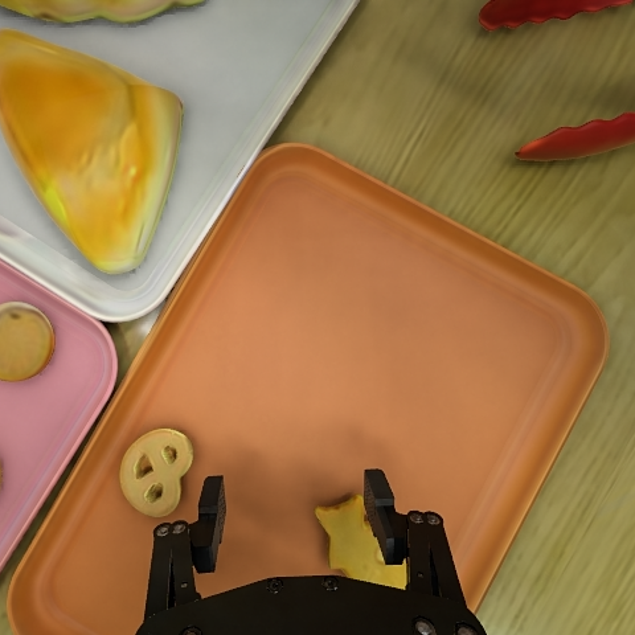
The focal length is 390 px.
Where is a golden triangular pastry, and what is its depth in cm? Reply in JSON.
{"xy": [94, 118], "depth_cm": 18.5}
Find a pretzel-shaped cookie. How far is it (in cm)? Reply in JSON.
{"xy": [159, 480], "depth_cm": 20.7}
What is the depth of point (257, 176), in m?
0.21
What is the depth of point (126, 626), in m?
0.21
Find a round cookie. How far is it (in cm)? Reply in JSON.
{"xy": [7, 340], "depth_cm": 21.1}
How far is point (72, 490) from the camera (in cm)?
20.5
